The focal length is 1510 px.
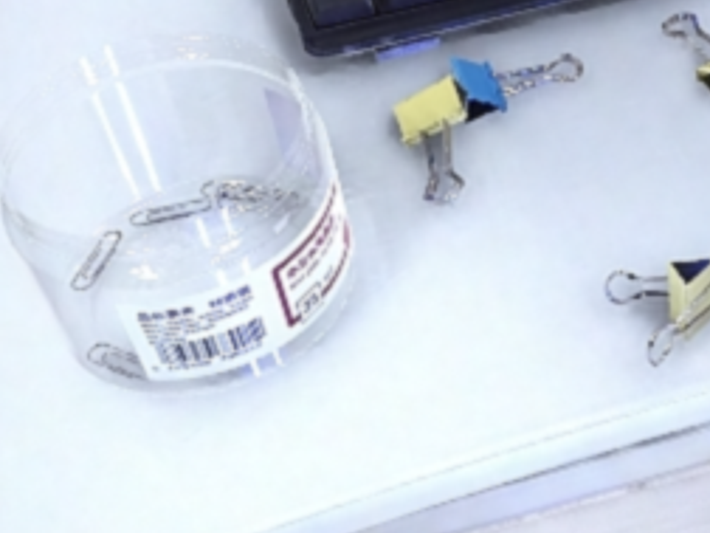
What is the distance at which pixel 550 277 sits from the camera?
494 mm

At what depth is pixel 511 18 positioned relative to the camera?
595 mm

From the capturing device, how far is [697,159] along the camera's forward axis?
0.522 metres

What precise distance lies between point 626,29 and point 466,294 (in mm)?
147

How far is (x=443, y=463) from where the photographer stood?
17.69 inches

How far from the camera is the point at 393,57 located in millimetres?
590

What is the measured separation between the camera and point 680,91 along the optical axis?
54.8cm

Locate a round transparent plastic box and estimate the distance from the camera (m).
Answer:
[271,249], 0.454 m

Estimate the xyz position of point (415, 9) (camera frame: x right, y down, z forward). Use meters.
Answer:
(0.024, -0.097, 0.580)

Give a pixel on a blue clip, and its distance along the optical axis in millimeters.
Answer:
(477, 100), 549 millimeters

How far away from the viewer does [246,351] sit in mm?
473

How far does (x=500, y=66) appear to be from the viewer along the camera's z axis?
1.889 ft

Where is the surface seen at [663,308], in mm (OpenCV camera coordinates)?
(99, 13, 476)
